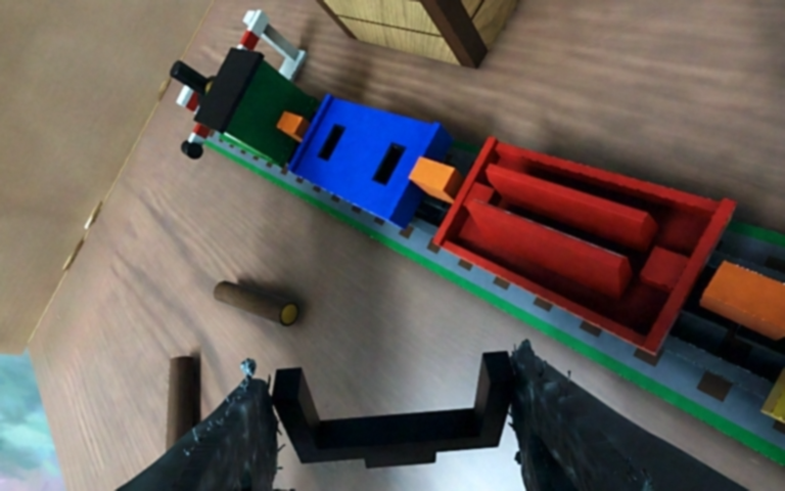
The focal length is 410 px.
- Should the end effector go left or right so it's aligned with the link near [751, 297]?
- Right.
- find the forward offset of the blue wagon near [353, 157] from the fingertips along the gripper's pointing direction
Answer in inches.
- 7 inches.
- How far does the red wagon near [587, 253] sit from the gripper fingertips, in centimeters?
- 8 centimeters.
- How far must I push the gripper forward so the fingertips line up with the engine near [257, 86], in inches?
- 8 inches.
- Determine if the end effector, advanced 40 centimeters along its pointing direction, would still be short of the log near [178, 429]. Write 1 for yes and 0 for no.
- 0
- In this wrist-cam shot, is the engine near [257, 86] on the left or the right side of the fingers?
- Left.
